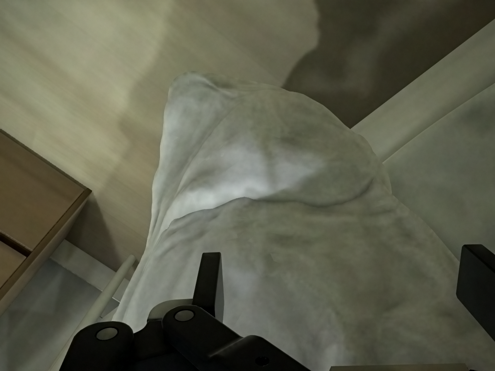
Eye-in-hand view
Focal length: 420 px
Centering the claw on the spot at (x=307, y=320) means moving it 0 centimetres left and 5 centimetres down.
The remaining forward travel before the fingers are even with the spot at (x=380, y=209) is 10 centimetres.
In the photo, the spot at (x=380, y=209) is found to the right of the gripper.
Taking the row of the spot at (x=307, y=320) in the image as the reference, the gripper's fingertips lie above it.
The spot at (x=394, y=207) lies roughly 11 centimetres from the fingertips.
